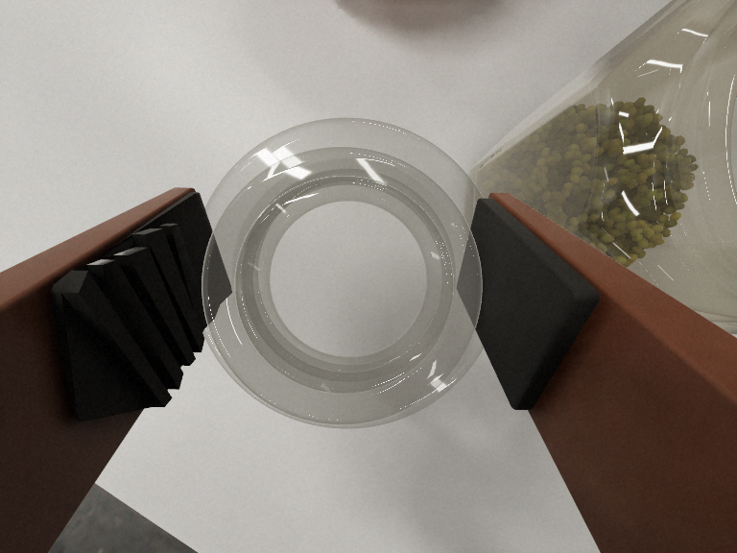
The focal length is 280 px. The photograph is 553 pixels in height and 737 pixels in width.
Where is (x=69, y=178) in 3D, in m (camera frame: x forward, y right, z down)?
(0.195, -0.205, -0.067)

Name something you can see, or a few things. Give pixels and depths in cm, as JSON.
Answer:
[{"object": "clear jar lid", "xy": [313, 316], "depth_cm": 5.8}]

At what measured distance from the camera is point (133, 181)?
7.76 inches

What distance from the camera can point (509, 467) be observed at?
225mm

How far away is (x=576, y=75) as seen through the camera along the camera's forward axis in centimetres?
20.5

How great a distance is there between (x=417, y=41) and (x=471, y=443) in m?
0.298

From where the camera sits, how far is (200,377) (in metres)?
0.209

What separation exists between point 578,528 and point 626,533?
0.993ft

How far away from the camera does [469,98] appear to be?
203 mm

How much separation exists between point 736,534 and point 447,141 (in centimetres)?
21.8

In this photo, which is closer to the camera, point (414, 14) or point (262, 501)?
point (414, 14)

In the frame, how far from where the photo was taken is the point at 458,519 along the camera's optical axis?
22.6cm

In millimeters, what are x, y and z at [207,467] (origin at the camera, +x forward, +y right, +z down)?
(214, -121, 143)

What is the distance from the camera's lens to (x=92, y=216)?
19.8 centimetres

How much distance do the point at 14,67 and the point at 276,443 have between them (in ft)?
1.026

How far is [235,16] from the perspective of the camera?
0.630 ft

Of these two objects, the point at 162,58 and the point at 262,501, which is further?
the point at 262,501

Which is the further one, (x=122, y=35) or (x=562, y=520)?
(x=562, y=520)
